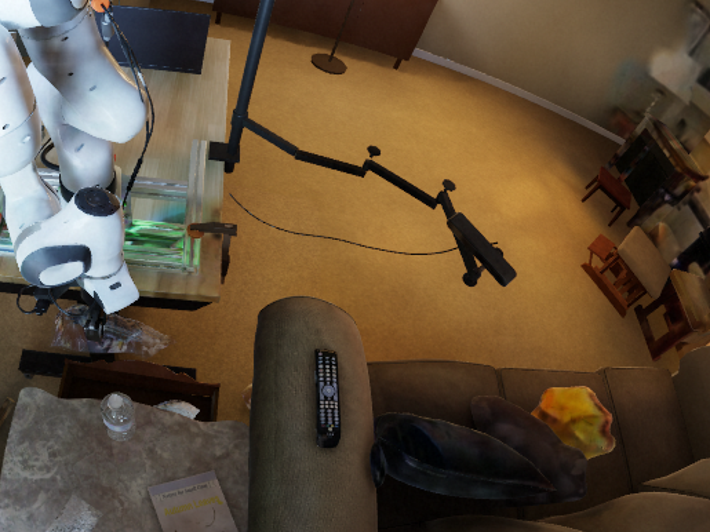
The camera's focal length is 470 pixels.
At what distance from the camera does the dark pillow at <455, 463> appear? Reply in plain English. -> Estimated at 0.93 m.
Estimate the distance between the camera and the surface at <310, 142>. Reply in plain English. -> 2.58 m or so.
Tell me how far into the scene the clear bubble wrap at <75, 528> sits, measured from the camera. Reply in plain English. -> Depth: 0.69 m.
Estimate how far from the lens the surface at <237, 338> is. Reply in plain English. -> Its depth is about 1.70 m.
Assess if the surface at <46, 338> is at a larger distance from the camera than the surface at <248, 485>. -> yes
